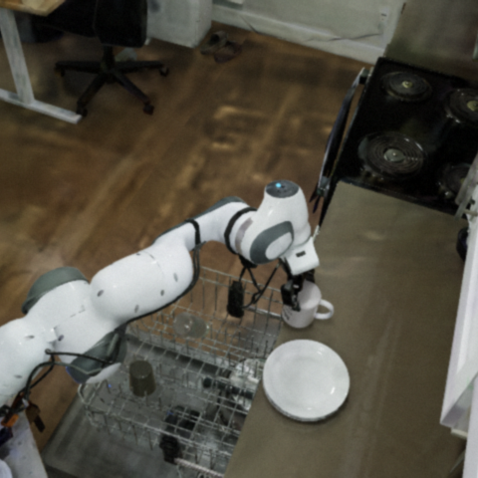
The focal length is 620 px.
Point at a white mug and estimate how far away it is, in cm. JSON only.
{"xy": [314, 299], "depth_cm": 148.5}
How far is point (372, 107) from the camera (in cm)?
221.1
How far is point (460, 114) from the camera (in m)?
2.216
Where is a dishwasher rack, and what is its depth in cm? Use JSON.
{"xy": [210, 382], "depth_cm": 178.7}
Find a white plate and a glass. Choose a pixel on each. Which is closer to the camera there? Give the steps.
White plate: at (311, 388), depth ~ 142.8 cm
Glass: at (147, 382), depth ~ 170.4 cm
Depths: 142.8 < 170.4
Closer: white plate
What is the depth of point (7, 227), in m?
2.853
